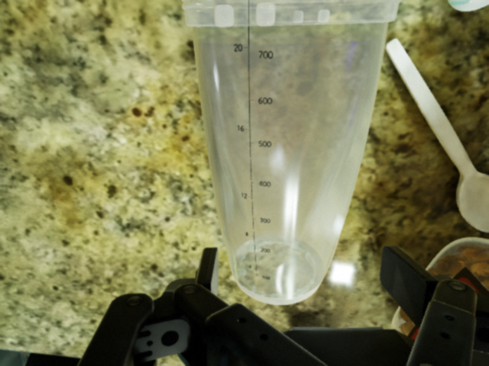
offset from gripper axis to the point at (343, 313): 69 mm to the right and 111 mm down.
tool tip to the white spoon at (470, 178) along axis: 59 mm.
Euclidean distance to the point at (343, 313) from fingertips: 168 mm.
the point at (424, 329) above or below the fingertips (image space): Below.
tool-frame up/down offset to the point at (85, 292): 95 mm down.
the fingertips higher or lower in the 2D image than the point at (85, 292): Higher.
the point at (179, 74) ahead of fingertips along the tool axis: 61 mm.
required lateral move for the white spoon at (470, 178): Right.
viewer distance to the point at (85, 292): 300 mm.
